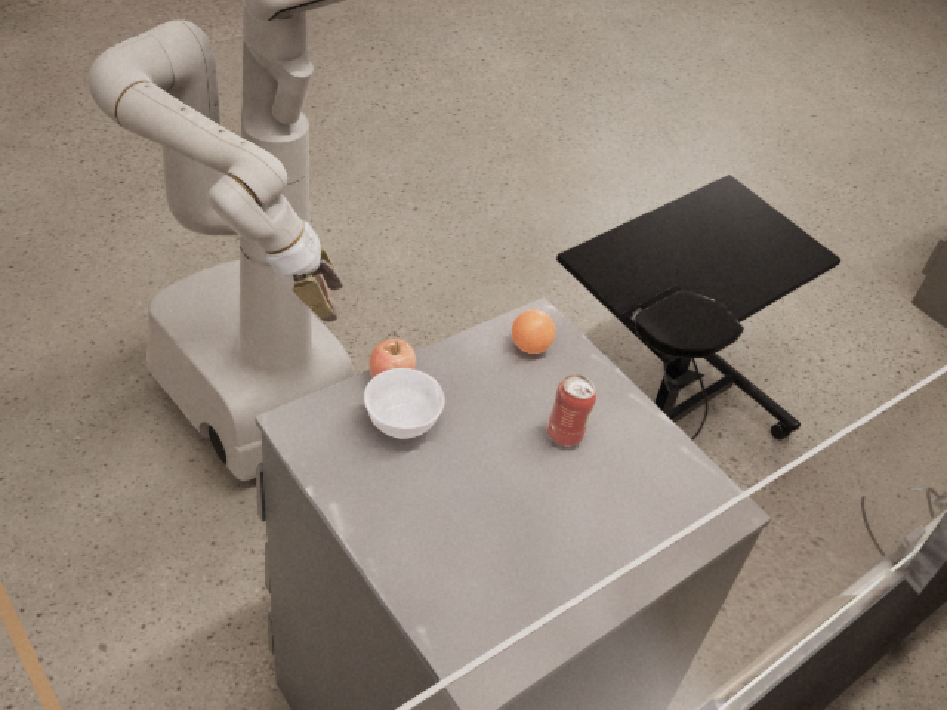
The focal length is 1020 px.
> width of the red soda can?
About 0.06 meters across.
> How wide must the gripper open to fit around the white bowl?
Approximately 0.13 meters.
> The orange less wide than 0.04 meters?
No
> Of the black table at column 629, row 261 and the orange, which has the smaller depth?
The orange is closer to the camera.
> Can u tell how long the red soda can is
Around 0.12 meters long.
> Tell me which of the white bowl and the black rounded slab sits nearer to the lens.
The white bowl is nearer the lens.
